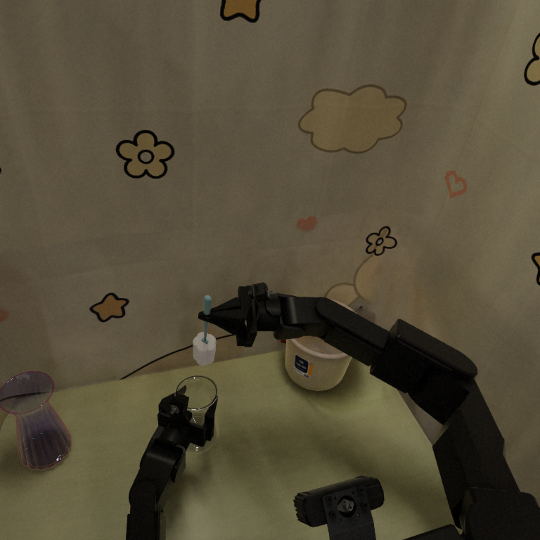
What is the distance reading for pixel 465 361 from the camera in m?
0.86

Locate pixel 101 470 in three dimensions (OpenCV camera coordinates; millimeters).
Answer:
(-375, 447, 1030)

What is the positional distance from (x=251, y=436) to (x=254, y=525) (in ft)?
0.67

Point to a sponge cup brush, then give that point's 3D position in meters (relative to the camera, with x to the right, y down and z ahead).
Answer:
(207, 344), at (-0.128, 0.154, 0.950)

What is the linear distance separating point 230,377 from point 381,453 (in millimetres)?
429

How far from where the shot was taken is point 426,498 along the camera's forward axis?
105.4 centimetres

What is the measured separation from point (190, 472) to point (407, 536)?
0.49 metres

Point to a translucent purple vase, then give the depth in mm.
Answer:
[44,436], 967 mm

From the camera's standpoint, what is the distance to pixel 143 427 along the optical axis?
1.12 metres

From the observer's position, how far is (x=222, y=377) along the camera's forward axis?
4.124 ft

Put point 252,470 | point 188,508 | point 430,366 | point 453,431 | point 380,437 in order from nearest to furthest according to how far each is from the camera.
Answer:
1. point 453,431
2. point 430,366
3. point 188,508
4. point 252,470
5. point 380,437

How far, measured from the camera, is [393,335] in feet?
2.83

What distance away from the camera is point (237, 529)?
964mm

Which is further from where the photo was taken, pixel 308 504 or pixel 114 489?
pixel 114 489

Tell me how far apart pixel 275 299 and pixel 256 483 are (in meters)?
0.46

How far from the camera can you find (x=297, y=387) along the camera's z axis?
125.8 cm

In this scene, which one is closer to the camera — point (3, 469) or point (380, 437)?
point (3, 469)

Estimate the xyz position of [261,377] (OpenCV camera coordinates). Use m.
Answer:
(-0.022, 0.295, 1.272)

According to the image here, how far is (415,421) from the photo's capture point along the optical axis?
121.0 cm
